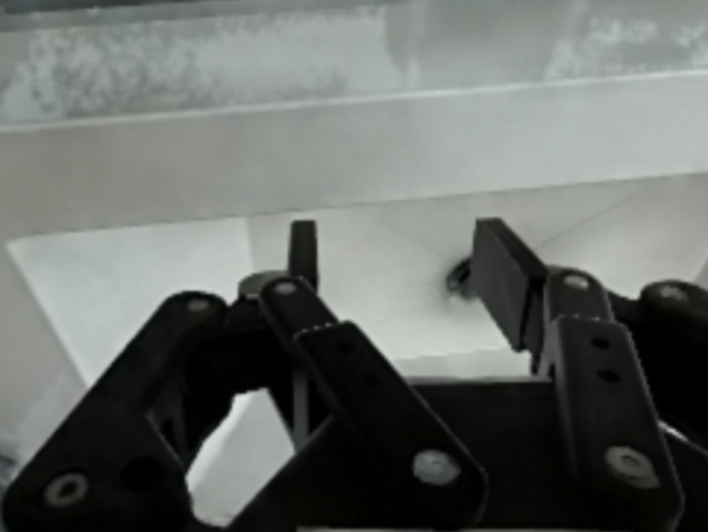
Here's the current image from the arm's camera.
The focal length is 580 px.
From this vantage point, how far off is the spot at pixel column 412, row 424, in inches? 3.3
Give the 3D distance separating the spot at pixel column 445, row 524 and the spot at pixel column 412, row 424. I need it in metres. 0.014
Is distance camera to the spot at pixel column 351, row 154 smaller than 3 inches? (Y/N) N
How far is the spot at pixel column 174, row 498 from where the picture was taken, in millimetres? 76
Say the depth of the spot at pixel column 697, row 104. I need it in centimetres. 22.1
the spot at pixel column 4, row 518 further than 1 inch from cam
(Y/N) Y
